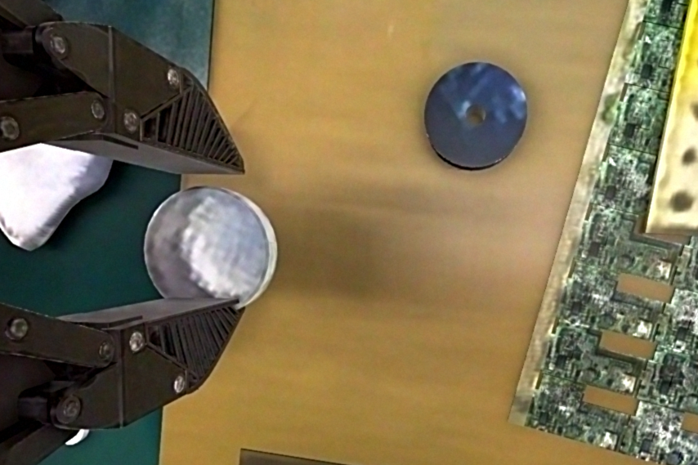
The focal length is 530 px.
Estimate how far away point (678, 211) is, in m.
0.211
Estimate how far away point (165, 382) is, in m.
0.143
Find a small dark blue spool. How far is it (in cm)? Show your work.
Location: (503, 119)
Edges: (475, 62), (475, 170)
Size in the image = 170 - 62 = 108 px
True size ≈ 4.2 cm
Depth = focal length · true size / size in the image = 530 · 4.2 / 108 = 20.6 cm
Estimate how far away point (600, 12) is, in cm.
21.6
